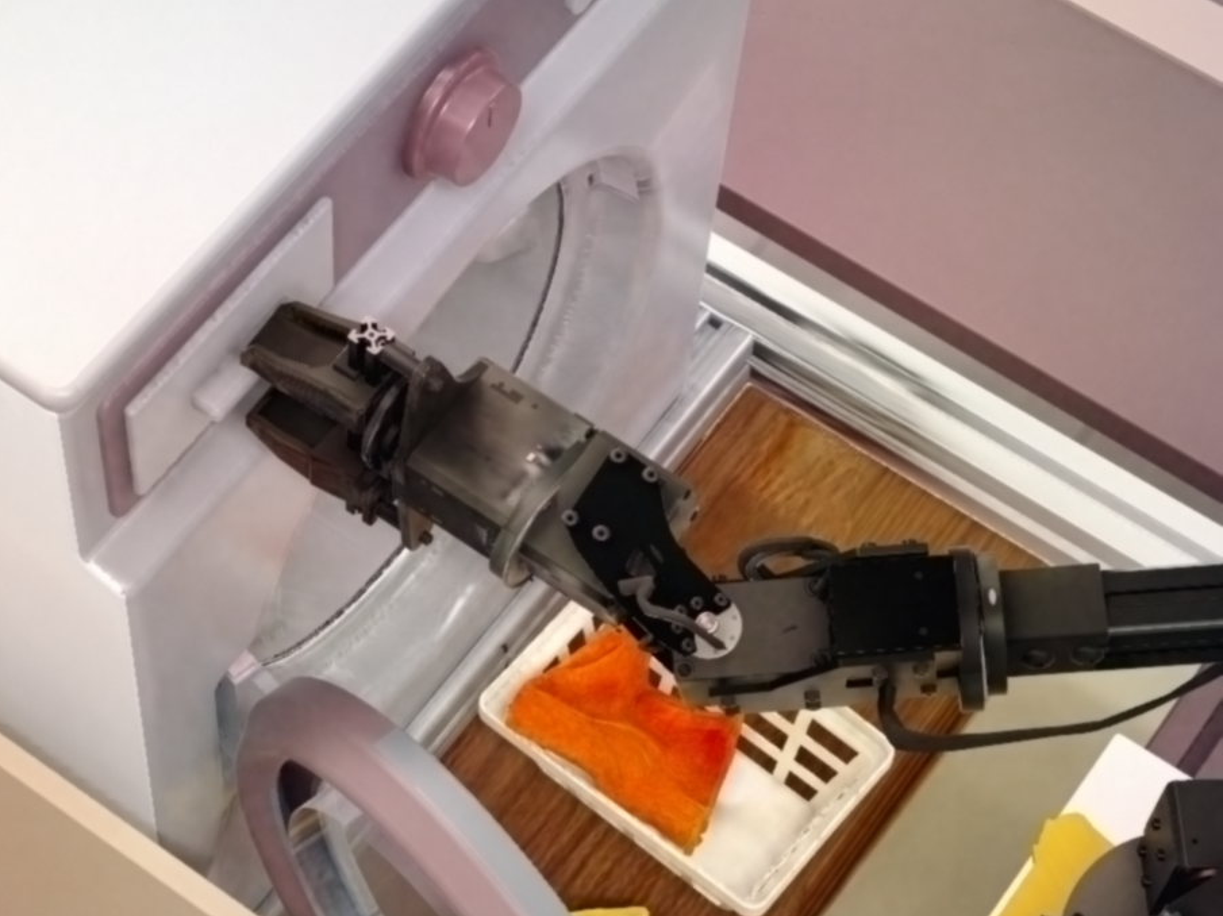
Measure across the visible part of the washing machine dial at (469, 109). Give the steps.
True span: about 4.7 cm
Opposite edges: (427, 182), (499, 61)
Span in pixels = sqrt((499 - 427)^2 + (182 - 61)^2) = 141 px
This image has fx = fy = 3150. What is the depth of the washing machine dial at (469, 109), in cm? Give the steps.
Distance = focal length * true span / span in pixels = 3150 * 4.7 / 141 = 105.0 cm
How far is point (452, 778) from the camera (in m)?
1.008
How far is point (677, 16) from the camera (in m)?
1.143
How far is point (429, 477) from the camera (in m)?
0.949
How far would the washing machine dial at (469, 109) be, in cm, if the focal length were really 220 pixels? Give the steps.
Distance = focal length * true span / span in pixels = 220 * 4.7 / 141 = 7.3 cm
